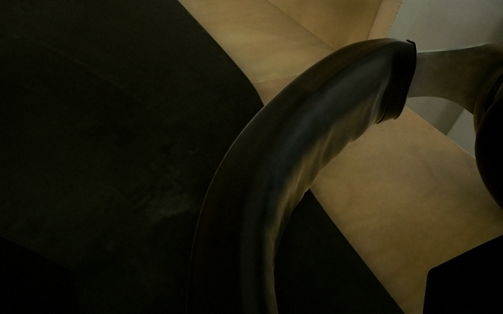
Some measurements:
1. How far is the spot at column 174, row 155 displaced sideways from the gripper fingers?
Left by 3.1 centimetres.
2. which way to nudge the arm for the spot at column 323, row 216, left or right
Right.
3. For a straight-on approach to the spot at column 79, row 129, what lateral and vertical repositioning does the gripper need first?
Left by 6.6 centimetres, then up by 2.2 centimetres.
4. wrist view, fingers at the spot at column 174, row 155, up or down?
Up.
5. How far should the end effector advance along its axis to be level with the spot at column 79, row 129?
7.3 centimetres.
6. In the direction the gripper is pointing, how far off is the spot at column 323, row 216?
7.2 centimetres.
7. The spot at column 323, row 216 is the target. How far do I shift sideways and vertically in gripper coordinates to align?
Right by 2.9 centimetres, then down by 1.3 centimetres.
